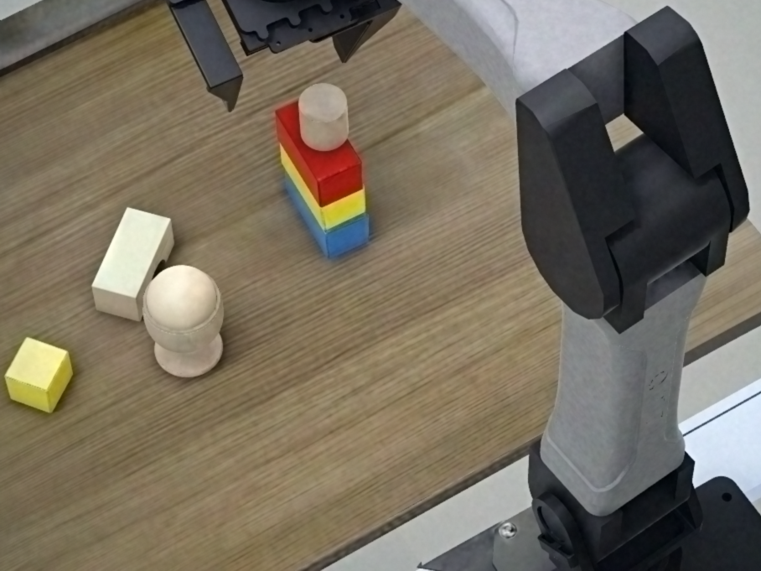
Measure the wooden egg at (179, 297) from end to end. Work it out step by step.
Actual size ≈ 4.1 cm
Endpoints: (146, 297), (216, 297)
Apparent size = 216 - 146 = 70 px
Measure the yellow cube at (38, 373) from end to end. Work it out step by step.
Actual size ≈ 4.0 cm
Endpoints: (24, 403), (52, 346)
Apparent size = √((52 - 24)² + (403 - 346)²) = 64 px
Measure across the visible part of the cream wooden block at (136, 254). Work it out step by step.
Actual size ≈ 6.7 cm
Endpoints: (111, 313), (154, 214)
Apparent size = √((154 - 111)² + (313 - 214)²) = 108 px
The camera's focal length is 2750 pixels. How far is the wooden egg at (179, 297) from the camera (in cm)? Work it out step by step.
Depth = focal length · actual size / apparent size = 2750 · 4.1 / 70 = 161.1 cm
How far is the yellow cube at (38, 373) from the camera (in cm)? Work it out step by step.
Depth = focal length · actual size / apparent size = 2750 · 4.0 / 64 = 171.9 cm
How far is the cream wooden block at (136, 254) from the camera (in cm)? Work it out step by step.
Depth = focal length · actual size / apparent size = 2750 · 6.7 / 108 = 170.6 cm
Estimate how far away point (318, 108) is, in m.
1.65
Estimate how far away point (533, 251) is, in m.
1.31
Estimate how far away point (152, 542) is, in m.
1.62
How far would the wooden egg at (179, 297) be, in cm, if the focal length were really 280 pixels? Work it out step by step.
Depth = focal length · actual size / apparent size = 280 · 4.1 / 70 = 16.4 cm
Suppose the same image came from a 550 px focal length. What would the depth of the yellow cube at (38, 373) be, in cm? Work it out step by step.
Depth = focal length · actual size / apparent size = 550 · 4.0 / 64 = 34.4 cm
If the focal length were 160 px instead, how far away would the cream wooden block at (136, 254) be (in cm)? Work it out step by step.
Depth = focal length · actual size / apparent size = 160 · 6.7 / 108 = 9.9 cm
